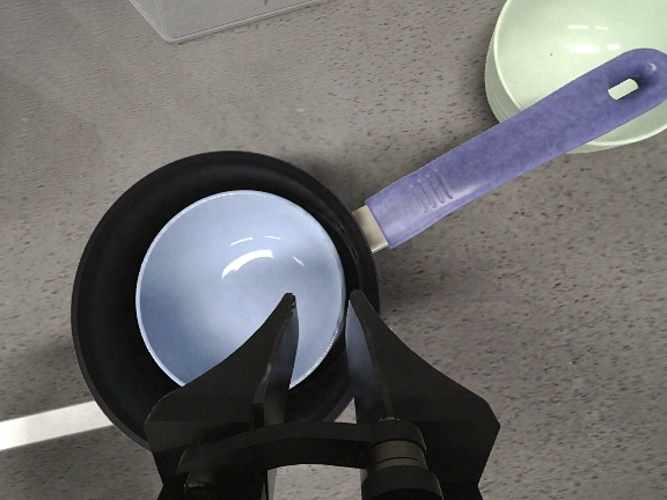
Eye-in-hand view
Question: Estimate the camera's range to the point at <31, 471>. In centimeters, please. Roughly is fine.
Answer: roughly 24 cm

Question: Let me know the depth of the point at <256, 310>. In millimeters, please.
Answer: roughly 232 mm

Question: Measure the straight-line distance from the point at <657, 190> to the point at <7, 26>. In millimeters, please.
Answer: roughly 590 mm

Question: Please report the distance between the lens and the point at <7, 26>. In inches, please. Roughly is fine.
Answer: roughly 11 in

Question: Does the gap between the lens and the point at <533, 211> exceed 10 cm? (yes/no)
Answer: yes

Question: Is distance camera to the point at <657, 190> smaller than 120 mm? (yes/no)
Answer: no

